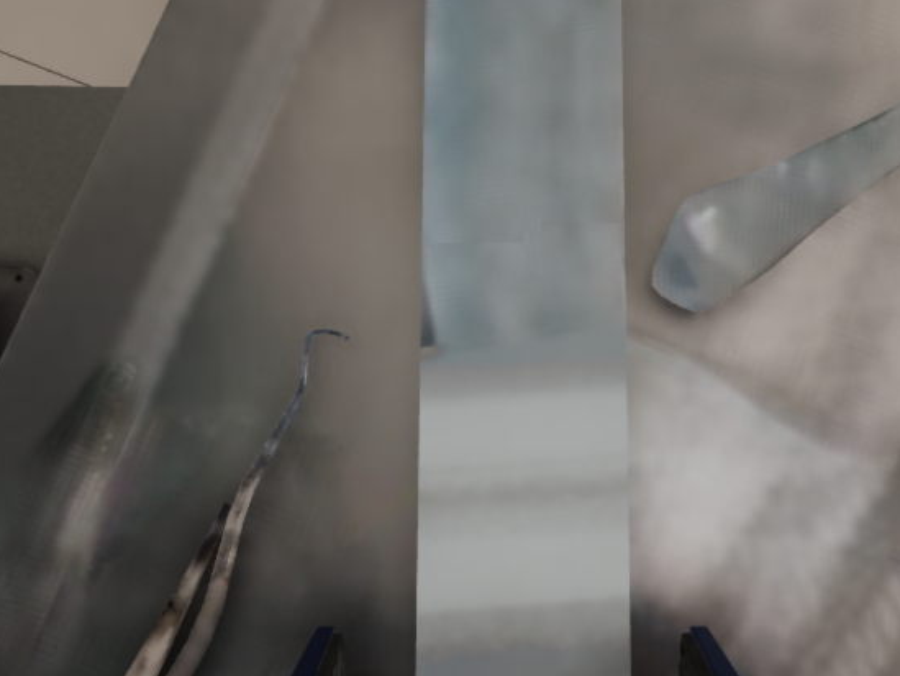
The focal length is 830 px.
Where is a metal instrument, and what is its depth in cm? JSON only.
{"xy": [204, 632], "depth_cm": 19.0}
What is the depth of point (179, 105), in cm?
20.6
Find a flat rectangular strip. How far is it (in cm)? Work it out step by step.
Pixel: (490, 161)
Edges: (421, 296), (626, 296)
Size in the image = 626 - 421 = 205 px
Real size ≈ 5.0 cm
Depth = focal length × real size / size in the image = 830 × 5.0 / 205 = 20.2 cm
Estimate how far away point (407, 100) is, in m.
0.209
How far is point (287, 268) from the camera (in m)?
0.204
